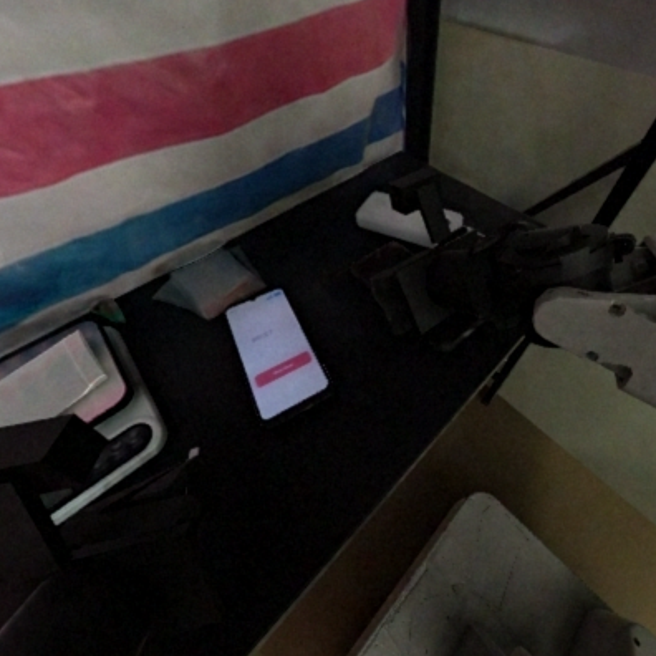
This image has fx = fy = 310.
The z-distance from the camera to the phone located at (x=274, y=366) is 14.2in.
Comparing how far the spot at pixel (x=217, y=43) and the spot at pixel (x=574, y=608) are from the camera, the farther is the spot at pixel (x=574, y=608).
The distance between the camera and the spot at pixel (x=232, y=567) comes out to 11.3in.
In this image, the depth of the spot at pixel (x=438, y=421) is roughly 11.5in.
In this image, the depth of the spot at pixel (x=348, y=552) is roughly 34.1in.
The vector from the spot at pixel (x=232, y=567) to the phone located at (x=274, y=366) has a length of 6.5in.
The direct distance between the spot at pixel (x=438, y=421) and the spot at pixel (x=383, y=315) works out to 5.5in.
